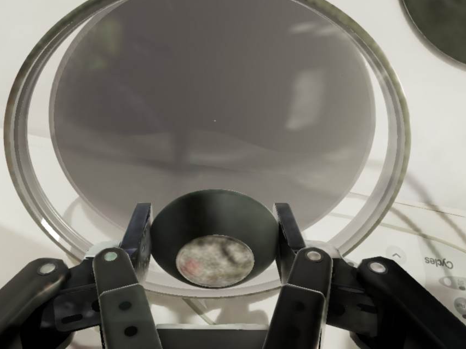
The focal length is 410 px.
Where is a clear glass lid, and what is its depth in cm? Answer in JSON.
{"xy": [309, 112], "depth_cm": 16.4}
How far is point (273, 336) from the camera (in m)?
0.095
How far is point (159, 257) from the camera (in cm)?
16.3
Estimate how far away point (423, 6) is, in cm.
30.2
